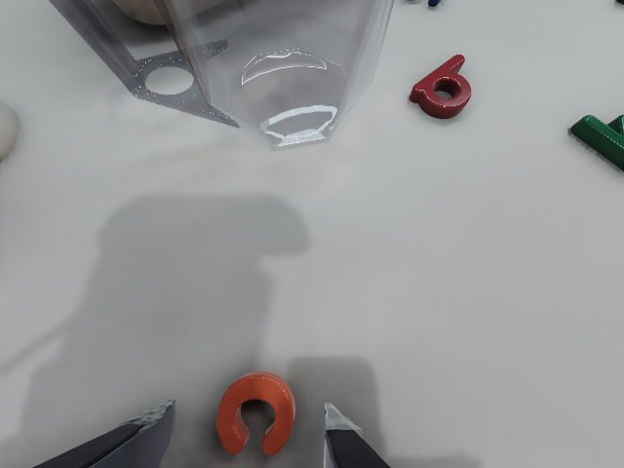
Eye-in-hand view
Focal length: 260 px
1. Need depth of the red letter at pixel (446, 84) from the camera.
12.4cm, roughly.
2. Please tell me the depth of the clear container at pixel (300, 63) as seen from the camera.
Around 7.2cm.
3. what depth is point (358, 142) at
Estimated at 11.9cm.
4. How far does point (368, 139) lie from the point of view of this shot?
About 11.9cm.
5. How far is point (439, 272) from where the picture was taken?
It's about 9.9cm away.
